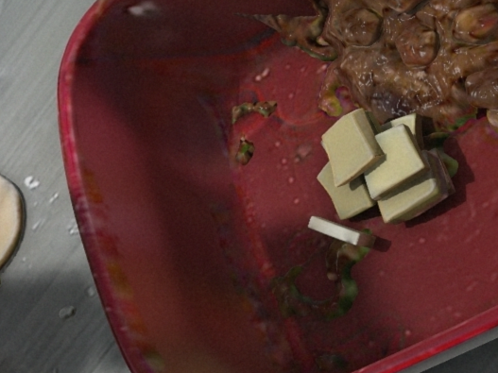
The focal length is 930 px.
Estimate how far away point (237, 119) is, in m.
0.529
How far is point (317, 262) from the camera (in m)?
0.471
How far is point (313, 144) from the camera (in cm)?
49.7
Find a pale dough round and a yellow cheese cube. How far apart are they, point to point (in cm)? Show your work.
Pale dough round: at (3, 232), depth ≈ 59.6 cm
Yellow cheese cube: at (359, 147), depth ≈ 45.0 cm
Gap across the image ≈ 20.5 cm
Depth gap = 59.6 − 45.0 = 14.6 cm
Distance = √(gap across the image² + depth gap²) = √(20.5² + 14.6²) = 25.2 cm
